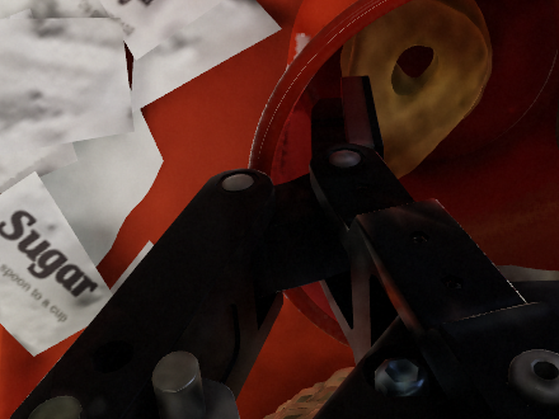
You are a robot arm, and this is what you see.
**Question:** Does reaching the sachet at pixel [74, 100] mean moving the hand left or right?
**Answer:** Left for the sachet at pixel [74, 100].

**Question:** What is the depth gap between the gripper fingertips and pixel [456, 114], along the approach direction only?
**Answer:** About 0.9 in, forward only.

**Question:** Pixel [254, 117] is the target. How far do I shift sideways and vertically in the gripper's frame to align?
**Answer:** It's 2.0 in left and 0.8 in down.

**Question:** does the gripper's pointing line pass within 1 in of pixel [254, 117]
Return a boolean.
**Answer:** false

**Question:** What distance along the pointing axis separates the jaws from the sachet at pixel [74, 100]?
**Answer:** Estimated 0.9 in.

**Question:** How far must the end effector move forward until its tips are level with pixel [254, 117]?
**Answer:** Approximately 1.6 in.

